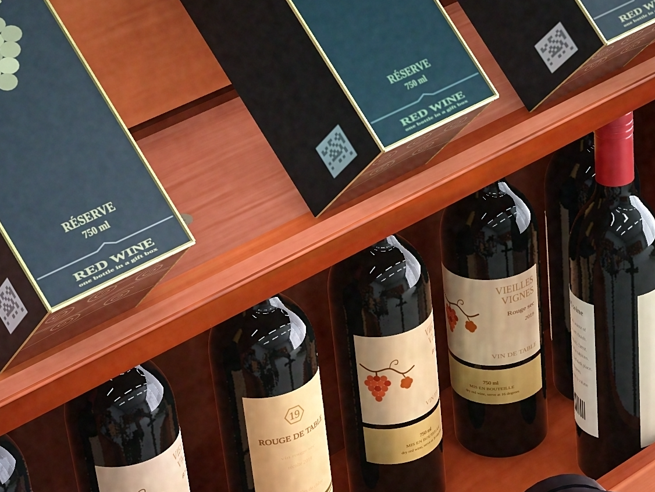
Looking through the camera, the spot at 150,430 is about 1.27 meters away.
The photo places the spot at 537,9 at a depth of 1.24 meters.
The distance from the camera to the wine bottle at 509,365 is 1.47 meters.
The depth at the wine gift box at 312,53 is 1.12 meters.
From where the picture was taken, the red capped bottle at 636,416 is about 1.44 meters away.
